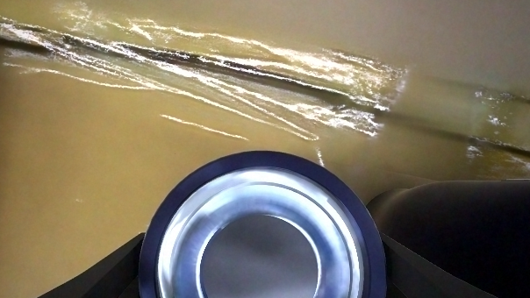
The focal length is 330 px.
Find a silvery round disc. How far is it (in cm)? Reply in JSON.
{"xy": [228, 259], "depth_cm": 9.4}
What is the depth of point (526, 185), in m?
0.130
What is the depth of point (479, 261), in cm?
11.9
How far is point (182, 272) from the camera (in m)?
0.093
